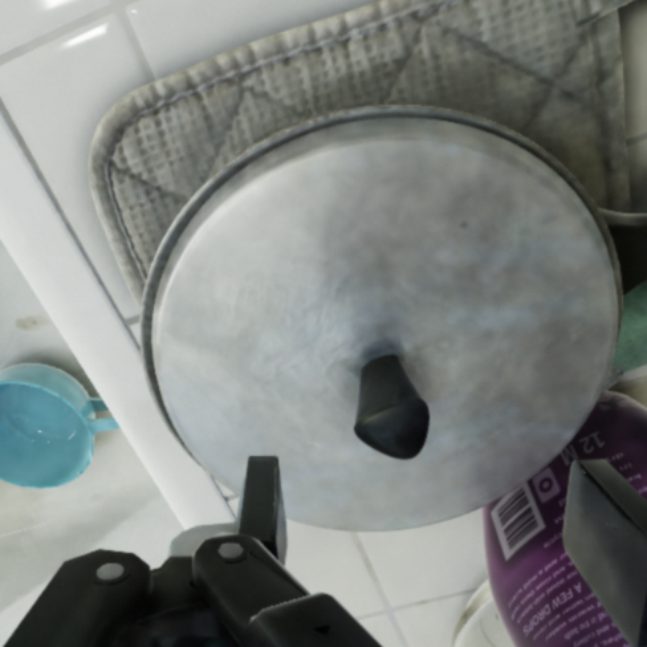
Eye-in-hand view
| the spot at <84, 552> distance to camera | 58.6 cm |
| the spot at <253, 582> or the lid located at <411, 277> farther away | The lid located at <411, 277> |
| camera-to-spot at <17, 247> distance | 30.4 cm |
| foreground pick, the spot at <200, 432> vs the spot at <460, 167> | The spot at <460, 167> |
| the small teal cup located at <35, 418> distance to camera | 58.3 cm |
